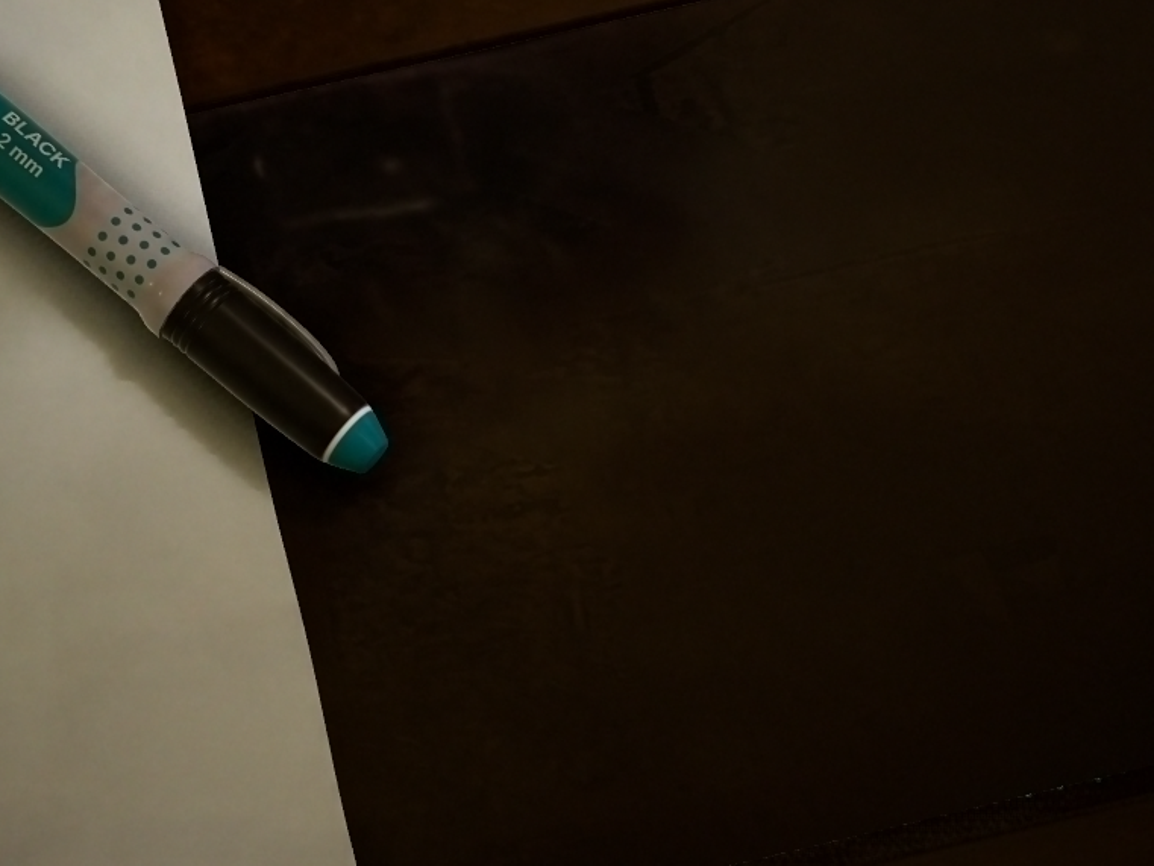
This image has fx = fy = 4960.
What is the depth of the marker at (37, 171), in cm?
105.4
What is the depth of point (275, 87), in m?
1.071
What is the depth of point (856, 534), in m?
1.044
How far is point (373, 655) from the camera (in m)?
1.035
